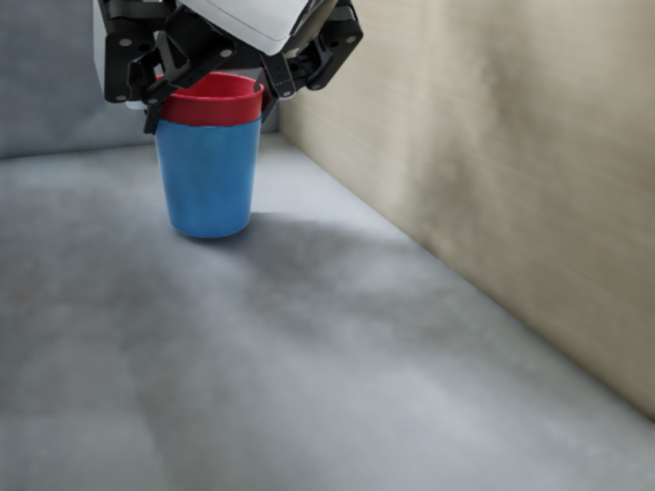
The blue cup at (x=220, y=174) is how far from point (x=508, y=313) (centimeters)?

19.5

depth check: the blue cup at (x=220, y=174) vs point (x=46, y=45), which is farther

point (x=46, y=45)

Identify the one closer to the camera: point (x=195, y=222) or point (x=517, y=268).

point (x=517, y=268)

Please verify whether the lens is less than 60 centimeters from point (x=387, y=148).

yes

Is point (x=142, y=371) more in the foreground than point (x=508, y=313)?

yes

